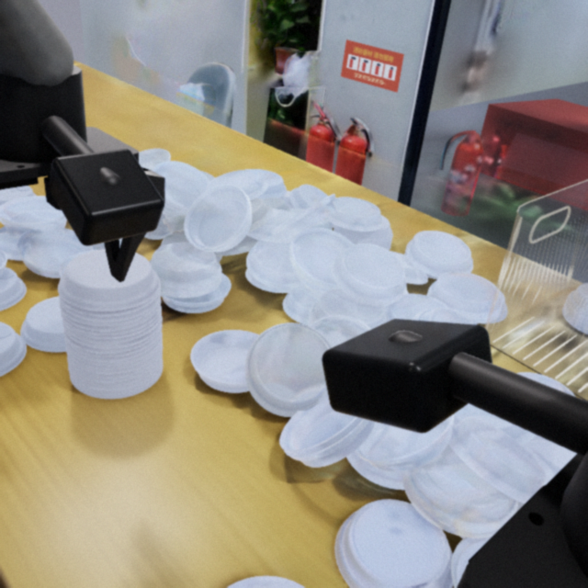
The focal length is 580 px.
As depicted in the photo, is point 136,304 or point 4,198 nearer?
point 136,304

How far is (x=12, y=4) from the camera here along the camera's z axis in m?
0.27

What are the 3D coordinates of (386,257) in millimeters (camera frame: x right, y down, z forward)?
(101, -40, 636)

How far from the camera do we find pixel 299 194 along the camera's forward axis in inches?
33.60

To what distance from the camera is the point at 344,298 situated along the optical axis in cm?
61.3

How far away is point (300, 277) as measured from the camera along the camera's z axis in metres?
0.63

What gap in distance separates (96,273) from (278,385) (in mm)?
181

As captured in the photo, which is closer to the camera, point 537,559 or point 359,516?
point 537,559

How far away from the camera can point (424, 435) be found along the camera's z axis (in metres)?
0.45

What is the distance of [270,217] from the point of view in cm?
70.1

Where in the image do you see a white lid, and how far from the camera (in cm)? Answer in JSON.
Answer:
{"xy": [227, 216], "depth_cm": 67.8}

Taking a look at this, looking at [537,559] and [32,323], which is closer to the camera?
[537,559]

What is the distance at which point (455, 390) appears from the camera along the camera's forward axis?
0.576 feet

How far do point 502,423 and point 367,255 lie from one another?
0.23 meters

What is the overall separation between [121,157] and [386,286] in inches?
14.31

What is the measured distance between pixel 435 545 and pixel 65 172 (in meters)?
0.33

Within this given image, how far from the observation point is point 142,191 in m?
0.29

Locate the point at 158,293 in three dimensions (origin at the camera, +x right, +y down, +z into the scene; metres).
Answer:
(-0.118, 0.000, 0.507)
